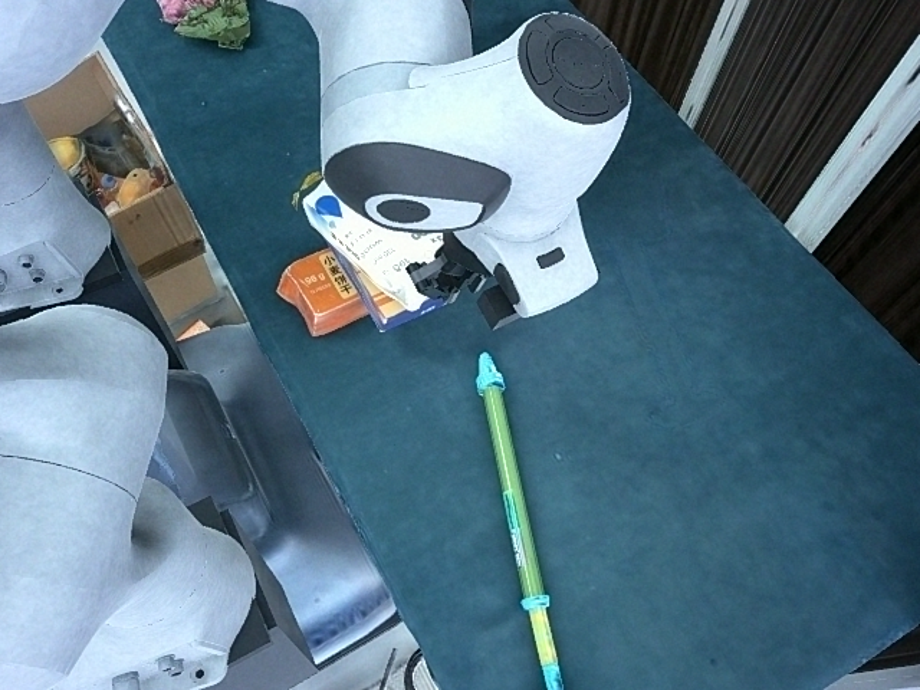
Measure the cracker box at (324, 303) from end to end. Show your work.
Real size ≈ 9.7 cm
Edge pixels: (297, 260), (339, 327)
Size in the image = √((339 − 297)² + (327 − 260)²) = 79 px
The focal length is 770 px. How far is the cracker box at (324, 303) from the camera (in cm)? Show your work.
Depth = focal length × real size ÷ size in the image = 770 × 9.7 ÷ 79 = 94.5 cm
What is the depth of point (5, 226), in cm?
86.5
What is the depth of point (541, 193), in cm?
46.4
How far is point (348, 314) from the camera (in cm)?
94.5
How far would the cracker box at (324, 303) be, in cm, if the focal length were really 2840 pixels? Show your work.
Depth = focal length × real size ÷ size in the image = 2840 × 9.7 ÷ 79 = 348.7 cm
